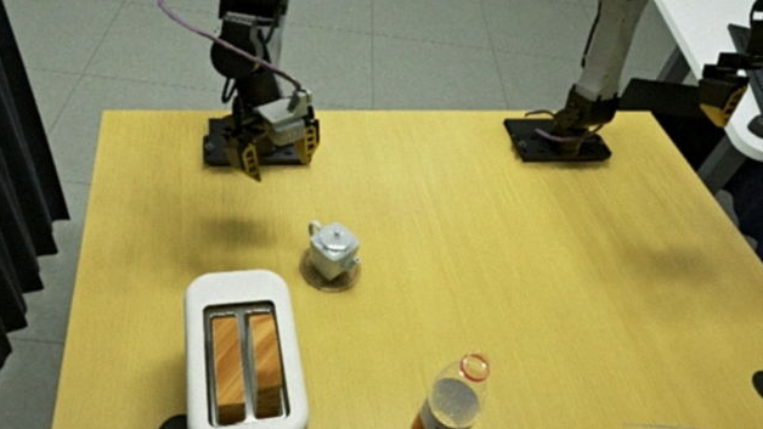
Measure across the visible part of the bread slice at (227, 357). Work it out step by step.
Physical size: about 10.8 cm
Endpoints: (225, 318), (231, 422)
Size in the image = sqrt((231 - 225)^2 + (422 - 318)^2) = 104 px
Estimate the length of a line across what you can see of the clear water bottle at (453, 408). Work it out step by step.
Physical size: about 6.2 cm
Endpoints: (426, 395), (476, 420)
Size in the image = sqrt((476 - 426)^2 + (420 - 395)^2) = 56 px
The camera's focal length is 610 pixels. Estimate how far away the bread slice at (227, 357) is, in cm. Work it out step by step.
Depth = focal length * physical size / size in the image = 610 * 10.8 / 104 = 63.3 cm
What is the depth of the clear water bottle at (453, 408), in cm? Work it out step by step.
Depth = focal length * physical size / size in the image = 610 * 6.2 / 56 = 67.5 cm
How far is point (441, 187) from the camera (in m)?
1.141
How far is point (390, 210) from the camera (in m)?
1.084
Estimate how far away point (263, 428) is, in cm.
62.2
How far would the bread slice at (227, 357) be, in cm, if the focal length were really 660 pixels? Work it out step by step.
Depth = focal length * physical size / size in the image = 660 * 10.8 / 104 = 68.5 cm
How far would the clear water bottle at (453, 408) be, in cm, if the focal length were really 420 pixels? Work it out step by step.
Depth = focal length * physical size / size in the image = 420 * 6.2 / 56 = 46.5 cm
